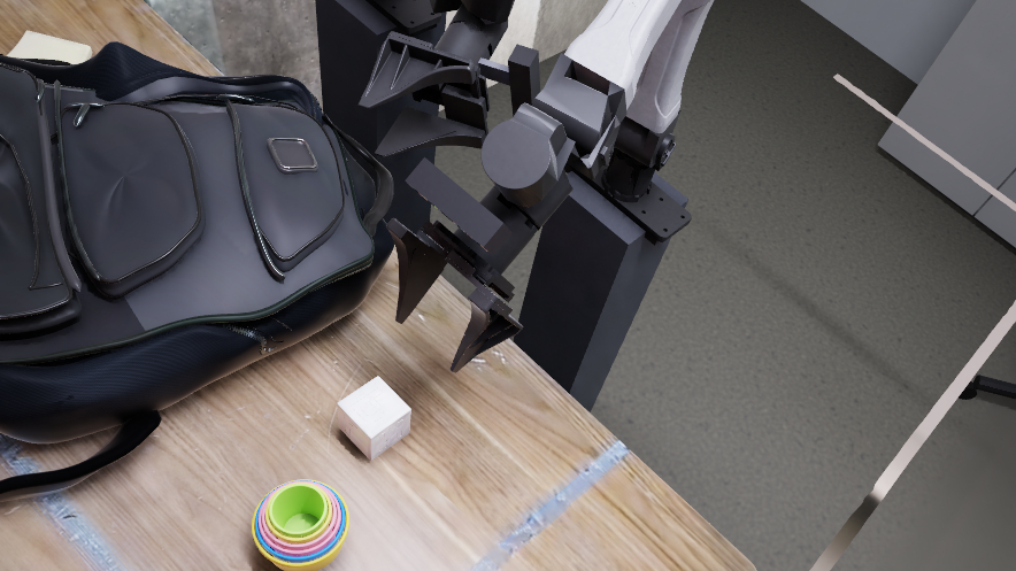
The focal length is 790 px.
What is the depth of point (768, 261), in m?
2.35
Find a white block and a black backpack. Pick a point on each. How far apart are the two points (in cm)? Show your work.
White block: at (375, 417), depth ≈ 79.4 cm
Black backpack: at (105, 217), depth ≈ 74.1 cm
Offset in the image plane ≈ 30.4 cm
Depth offset = 79.4 − 74.1 = 5.3 cm
Distance = √(offset in the image plane² + depth offset²) = √(30.4² + 5.3²) = 30.9 cm
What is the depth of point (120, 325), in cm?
71.4
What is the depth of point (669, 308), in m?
2.17
